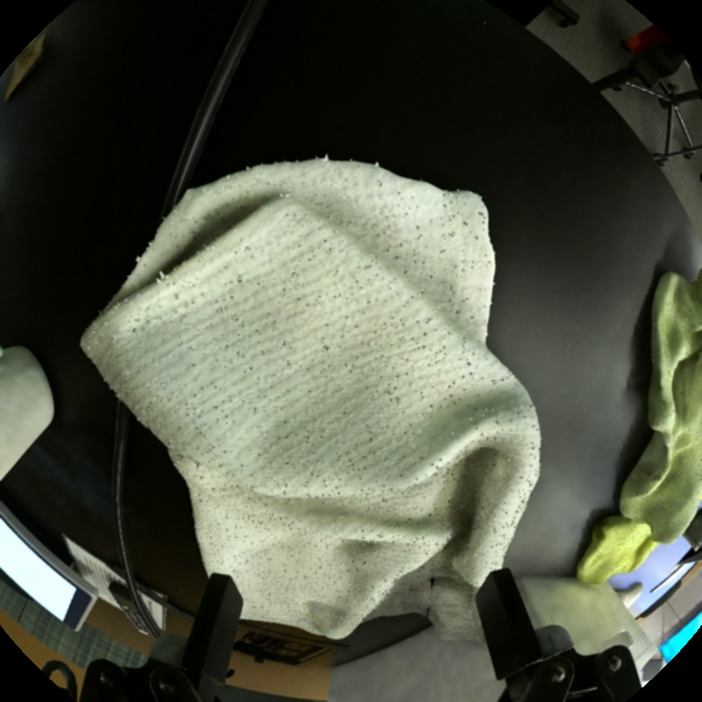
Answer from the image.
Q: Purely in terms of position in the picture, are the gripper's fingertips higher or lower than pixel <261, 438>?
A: lower
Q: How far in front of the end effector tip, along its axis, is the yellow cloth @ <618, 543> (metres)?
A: 0.038 metres
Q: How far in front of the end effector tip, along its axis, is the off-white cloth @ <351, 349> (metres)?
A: 0.048 metres
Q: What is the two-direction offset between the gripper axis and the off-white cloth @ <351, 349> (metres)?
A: left: 0.004 metres, up: 0.066 metres
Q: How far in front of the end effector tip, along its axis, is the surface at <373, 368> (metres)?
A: 0.045 metres
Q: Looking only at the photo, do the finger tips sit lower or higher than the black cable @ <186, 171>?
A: lower
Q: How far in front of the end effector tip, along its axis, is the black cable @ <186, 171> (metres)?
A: 0.048 metres
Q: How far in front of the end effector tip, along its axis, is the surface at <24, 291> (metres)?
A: 0.058 metres
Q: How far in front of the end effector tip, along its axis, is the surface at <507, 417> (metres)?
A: 0.035 metres
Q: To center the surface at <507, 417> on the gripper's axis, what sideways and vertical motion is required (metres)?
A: right: 0.060 metres, up: 0.041 metres
